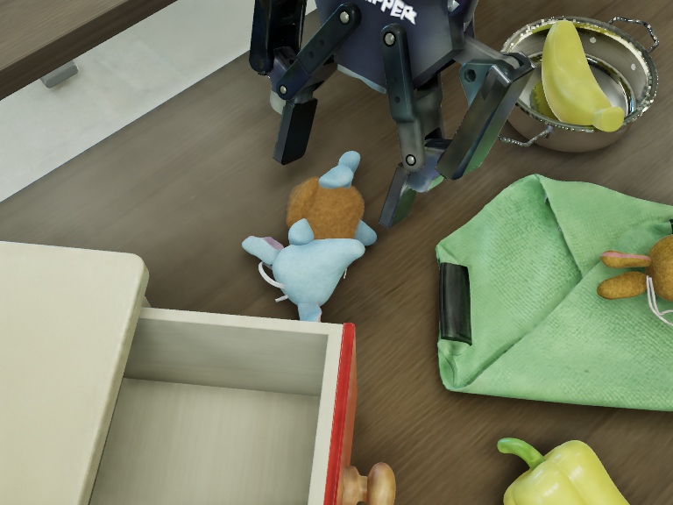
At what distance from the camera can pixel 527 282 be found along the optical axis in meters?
0.407

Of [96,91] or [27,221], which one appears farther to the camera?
[96,91]

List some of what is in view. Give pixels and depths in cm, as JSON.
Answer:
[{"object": "orange plush toy", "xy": [627, 288], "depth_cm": 38.3}, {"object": "yellow banana", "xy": [570, 60], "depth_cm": 45.9}]

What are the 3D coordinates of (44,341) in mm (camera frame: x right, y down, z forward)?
(-115, 35, 281)

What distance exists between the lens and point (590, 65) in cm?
49.5

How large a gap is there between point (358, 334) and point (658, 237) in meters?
0.183

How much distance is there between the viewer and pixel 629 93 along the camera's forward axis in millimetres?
478

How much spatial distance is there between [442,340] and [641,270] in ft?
0.393

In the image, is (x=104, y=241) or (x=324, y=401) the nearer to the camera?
(x=324, y=401)

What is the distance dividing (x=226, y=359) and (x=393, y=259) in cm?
13.3

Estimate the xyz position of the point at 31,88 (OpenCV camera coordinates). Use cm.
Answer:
(-63.1, -33.7, 146.7)

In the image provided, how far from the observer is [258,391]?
367mm

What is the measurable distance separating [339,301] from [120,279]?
148 millimetres

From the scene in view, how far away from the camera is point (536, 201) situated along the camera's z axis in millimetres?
429

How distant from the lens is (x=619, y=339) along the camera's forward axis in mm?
382

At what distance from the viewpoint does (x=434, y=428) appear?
0.370 m

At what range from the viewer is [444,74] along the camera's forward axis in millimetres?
497

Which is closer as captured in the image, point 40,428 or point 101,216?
point 40,428
